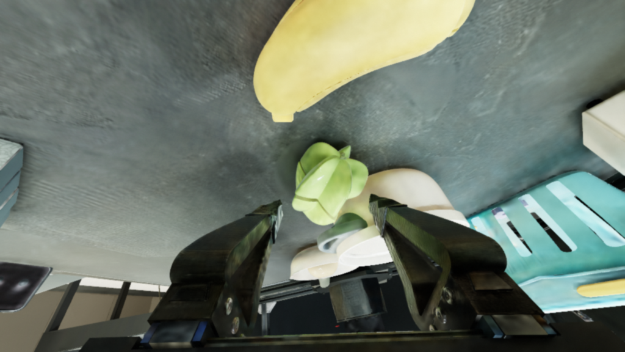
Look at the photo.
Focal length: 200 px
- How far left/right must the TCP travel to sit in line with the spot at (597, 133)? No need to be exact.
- 21 centimeters to the right
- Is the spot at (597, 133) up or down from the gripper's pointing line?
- Up
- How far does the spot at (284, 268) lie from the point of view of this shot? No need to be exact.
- 41 centimeters
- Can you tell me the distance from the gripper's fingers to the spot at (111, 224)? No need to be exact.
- 19 centimeters
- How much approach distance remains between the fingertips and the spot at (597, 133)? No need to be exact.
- 3 centimeters
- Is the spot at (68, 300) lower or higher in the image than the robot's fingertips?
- Lower
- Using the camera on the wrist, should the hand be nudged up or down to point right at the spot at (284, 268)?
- Down
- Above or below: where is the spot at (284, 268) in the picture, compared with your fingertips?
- Below
